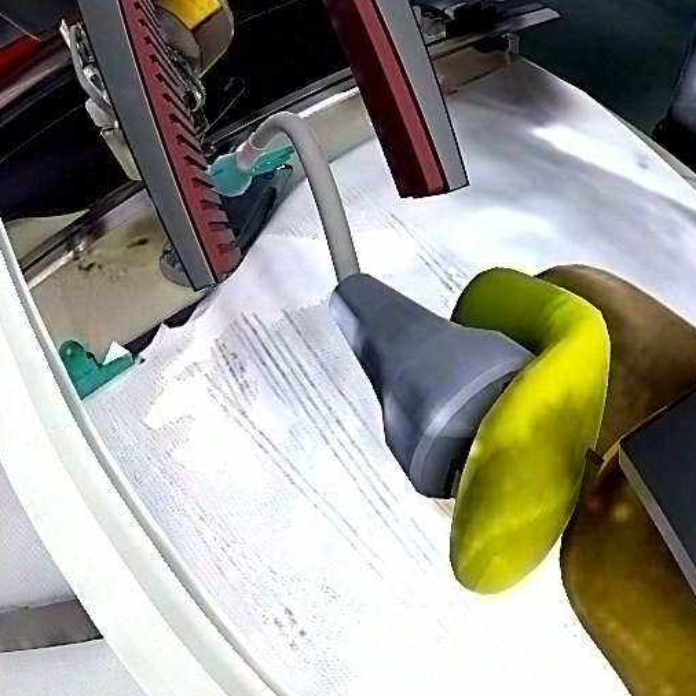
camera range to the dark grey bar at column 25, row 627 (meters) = 0.35
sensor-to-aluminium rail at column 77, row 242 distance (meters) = 0.59
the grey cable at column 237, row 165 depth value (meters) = 0.14
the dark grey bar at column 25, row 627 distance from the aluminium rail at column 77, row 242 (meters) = 0.53
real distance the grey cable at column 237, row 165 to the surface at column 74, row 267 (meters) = 0.58
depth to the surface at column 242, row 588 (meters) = 0.38
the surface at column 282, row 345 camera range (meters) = 0.48
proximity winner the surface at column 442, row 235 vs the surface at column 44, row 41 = surface at column 442, row 235
